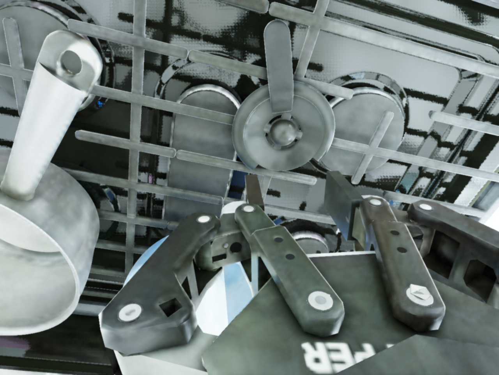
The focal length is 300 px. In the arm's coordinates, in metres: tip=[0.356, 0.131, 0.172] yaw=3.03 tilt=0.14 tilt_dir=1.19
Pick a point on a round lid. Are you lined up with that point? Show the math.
Round lid: at (251, 154)
Going straight down, the gripper lands at: (269, 108)
Offset right in the picture: about -0.019 m
Offset up in the picture: about -0.047 m
Picture right, in the arm's axes = (cos(yaw), sin(yaw)) = (cos(3.03), sin(3.03)) = (-0.994, 0.111)
Picture up, in the arm's axes = (-sin(yaw), cos(yaw)) = (-0.111, -0.994)
Move = offset right * picture right + offset up * picture up = -0.019 * (-0.994, 0.111) + (-0.047) * (-0.111, -0.994) = (0.024, 0.045) m
Goal = tip + move = (0.356, 0.131) + (0.024, 0.045) = (0.380, 0.176) m
Distance to move = sqrt(0.024^2 + 0.045^2) = 0.051 m
Lined up (within 0.02 m)? 0.051 >= 0.02, so no
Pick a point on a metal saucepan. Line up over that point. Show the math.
Metal saucepan: at (41, 225)
Going straight down, the gripper lands at: (269, 108)
Offset right in the picture: about -0.197 m
Offset up in the picture: about -0.065 m
Picture right, in the arm's axes = (cos(yaw), sin(yaw)) = (cos(3.03), sin(3.03)) = (-0.994, 0.111)
Picture up, in the arm's axes = (-sin(yaw), cos(yaw)) = (-0.111, -0.994)
Move = offset right * picture right + offset up * picture up = -0.197 * (-0.994, 0.111) + (-0.065) * (-0.111, -0.994) = (0.203, 0.043) m
Goal = tip + move = (0.356, 0.131) + (0.203, 0.043) = (0.559, 0.174) m
Distance to move = sqrt(0.203^2 + 0.043^2) = 0.208 m
Lined up before the move (within 0.02 m)? 0.208 >= 0.02, so no
